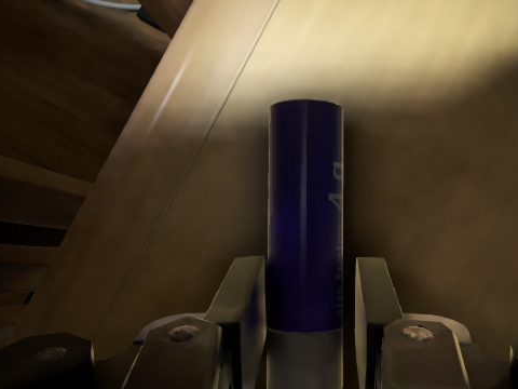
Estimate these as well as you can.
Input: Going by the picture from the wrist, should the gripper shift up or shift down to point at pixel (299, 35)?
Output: up
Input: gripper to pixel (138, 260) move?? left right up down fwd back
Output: left by 4.4 cm, up by 0.7 cm, forward by 0.6 cm
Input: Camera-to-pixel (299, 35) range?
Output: approx. 13.4 cm
